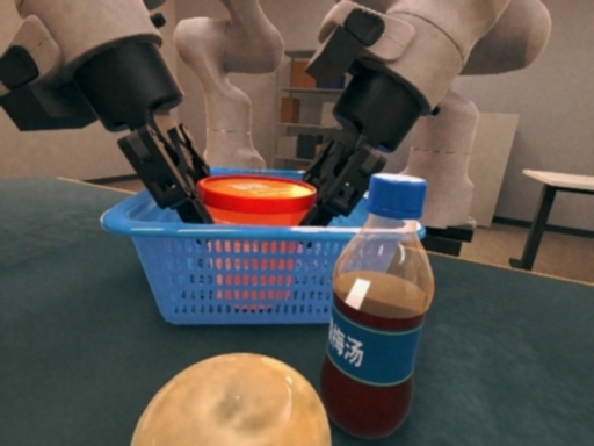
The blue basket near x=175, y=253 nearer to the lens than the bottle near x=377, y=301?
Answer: Nope.
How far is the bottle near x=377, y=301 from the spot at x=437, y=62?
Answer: 21.5 centimeters.
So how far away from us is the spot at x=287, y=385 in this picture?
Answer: 11.5 centimeters.
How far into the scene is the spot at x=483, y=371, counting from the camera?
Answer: 26.5 centimeters.
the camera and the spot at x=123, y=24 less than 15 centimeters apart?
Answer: Nope.
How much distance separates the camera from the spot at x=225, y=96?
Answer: 74.1 centimeters.
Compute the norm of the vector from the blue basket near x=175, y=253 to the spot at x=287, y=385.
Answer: 16.8 centimeters.
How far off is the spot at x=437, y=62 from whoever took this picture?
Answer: 26.5 centimeters.
